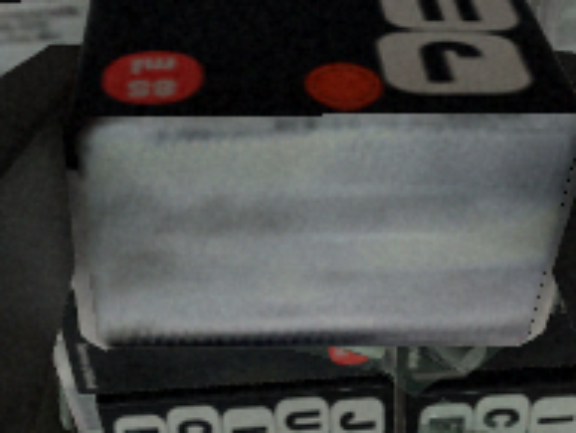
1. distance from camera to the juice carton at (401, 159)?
0.094 metres
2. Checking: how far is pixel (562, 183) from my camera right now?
0.097 metres
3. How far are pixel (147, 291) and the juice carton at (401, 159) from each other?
0.029 metres
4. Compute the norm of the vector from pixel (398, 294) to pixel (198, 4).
0.036 metres
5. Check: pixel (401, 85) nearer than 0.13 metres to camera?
yes
